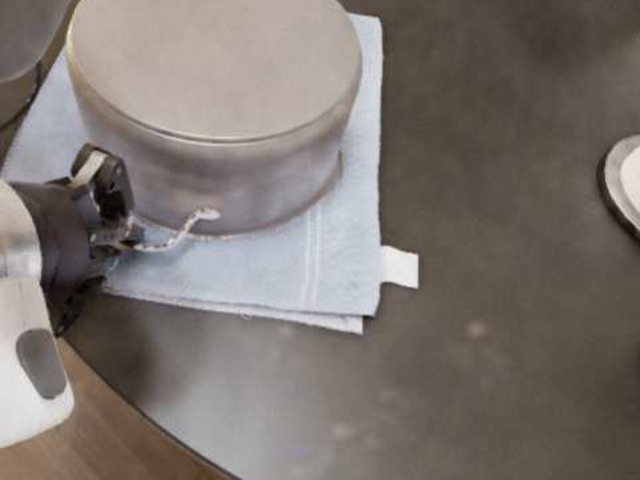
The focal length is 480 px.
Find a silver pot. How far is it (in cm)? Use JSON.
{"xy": [254, 45], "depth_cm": 37.7}
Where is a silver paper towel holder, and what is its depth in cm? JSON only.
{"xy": [624, 216], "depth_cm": 46.9}
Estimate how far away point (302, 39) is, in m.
0.386
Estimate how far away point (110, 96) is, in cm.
33.8
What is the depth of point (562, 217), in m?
0.476
